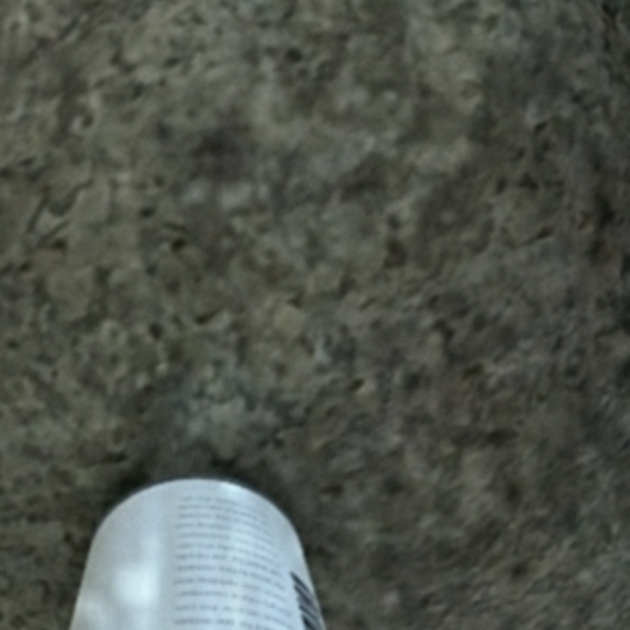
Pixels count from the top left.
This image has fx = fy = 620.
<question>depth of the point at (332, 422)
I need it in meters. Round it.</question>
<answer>0.21 meters</answer>
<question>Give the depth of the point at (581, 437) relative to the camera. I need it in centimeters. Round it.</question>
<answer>23 centimeters</answer>
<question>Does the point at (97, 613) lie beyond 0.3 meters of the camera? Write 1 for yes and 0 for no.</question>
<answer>0</answer>
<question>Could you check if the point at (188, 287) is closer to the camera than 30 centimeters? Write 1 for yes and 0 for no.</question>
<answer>1</answer>
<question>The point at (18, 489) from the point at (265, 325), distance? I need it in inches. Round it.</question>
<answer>4 inches</answer>
